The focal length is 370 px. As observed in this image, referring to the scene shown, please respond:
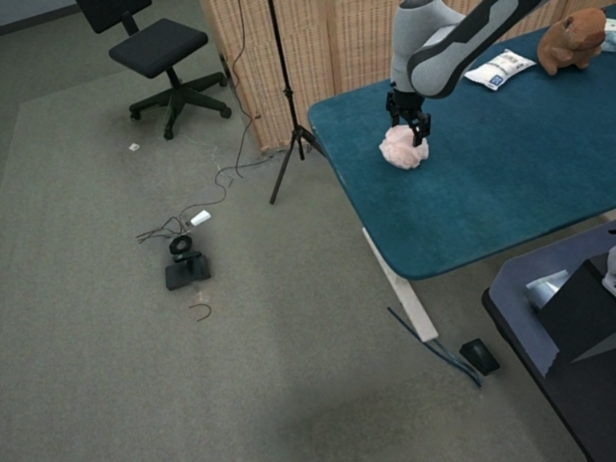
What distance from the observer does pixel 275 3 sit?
1579mm

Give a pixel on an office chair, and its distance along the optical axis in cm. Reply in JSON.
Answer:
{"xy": [166, 35], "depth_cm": 225.1}

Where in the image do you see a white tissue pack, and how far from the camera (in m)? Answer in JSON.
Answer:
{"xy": [484, 73], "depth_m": 1.164}

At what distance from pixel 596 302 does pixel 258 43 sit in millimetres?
1590

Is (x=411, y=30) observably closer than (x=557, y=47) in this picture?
Yes

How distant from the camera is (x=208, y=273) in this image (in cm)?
177.6

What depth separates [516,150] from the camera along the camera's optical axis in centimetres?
100.5

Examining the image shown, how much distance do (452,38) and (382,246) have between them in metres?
0.453

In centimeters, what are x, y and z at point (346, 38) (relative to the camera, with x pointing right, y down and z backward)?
(17.8, -90.0, -175.1)

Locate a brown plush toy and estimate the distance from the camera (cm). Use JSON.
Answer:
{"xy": [586, 39], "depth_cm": 101.6}

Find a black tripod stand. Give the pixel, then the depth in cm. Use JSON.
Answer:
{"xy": [287, 91], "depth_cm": 169.8}

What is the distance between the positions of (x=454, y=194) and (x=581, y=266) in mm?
314

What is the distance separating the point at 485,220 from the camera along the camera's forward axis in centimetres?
89.2

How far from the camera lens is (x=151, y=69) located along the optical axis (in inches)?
81.62

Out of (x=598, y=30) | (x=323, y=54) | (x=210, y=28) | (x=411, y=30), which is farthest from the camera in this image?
(x=323, y=54)

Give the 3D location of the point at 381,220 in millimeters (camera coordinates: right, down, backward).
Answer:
(184, -25, -935)

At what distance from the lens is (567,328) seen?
0.937 metres

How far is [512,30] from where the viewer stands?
67.24 inches

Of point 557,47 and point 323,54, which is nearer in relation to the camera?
point 557,47

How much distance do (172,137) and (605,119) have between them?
7.341ft

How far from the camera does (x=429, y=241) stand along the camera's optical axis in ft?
2.892
